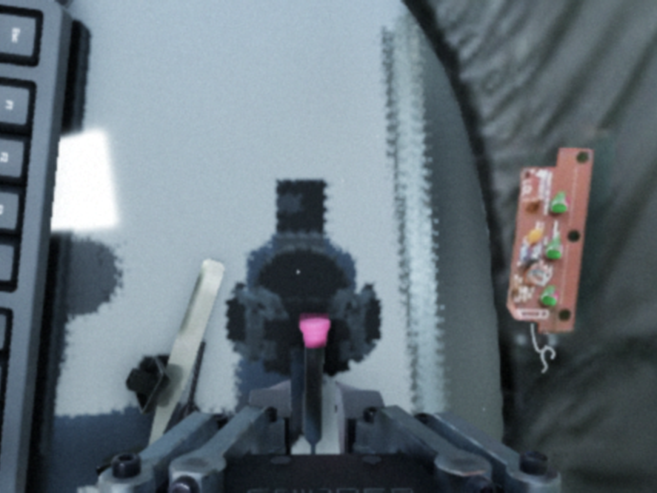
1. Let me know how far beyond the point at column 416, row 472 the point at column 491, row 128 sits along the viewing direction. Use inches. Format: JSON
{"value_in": 4.2}
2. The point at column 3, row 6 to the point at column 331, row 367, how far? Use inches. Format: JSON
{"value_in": 7.0}
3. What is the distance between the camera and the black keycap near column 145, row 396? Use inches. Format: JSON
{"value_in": 9.5}
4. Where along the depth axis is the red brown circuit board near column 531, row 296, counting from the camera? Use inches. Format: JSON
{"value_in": 9.5}
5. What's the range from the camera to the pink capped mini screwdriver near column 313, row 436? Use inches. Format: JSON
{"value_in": 9.5}
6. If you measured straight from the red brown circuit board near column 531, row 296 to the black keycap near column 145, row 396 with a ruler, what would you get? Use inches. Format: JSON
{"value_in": 6.0}
